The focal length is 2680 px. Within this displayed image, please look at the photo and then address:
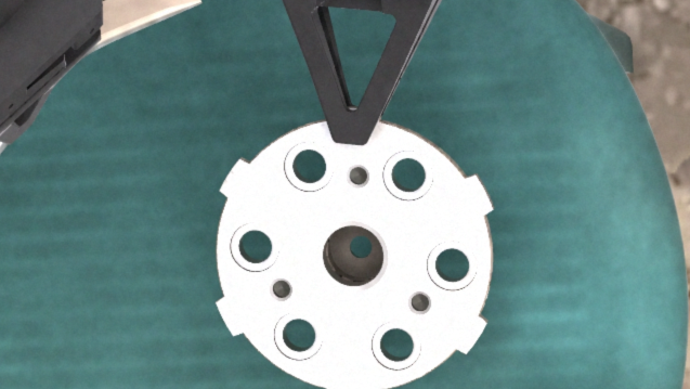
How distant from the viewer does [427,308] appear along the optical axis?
1.16 meters

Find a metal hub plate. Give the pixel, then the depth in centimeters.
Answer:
(382, 301), 116.3 centimeters

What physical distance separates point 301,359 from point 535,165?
0.15 meters

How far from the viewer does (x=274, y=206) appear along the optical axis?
116.4 centimetres

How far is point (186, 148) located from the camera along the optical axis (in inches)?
49.87

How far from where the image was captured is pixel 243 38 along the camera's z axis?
1.27 meters

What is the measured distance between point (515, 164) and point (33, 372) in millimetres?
247

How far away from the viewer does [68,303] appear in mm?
1264

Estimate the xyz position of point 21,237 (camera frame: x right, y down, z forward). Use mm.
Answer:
(-154, 21, 1273)

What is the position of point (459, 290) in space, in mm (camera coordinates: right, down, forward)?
(49, 42, 1156)

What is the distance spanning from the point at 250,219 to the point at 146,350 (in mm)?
120

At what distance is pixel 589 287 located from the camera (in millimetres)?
1223

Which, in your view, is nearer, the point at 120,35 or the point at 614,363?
the point at 120,35

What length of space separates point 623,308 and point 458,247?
105 mm

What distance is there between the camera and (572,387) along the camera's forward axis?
1217 mm

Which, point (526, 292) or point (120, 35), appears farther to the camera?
point (526, 292)

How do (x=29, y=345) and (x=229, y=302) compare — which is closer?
(x=229, y=302)

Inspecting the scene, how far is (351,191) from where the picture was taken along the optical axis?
3.796ft
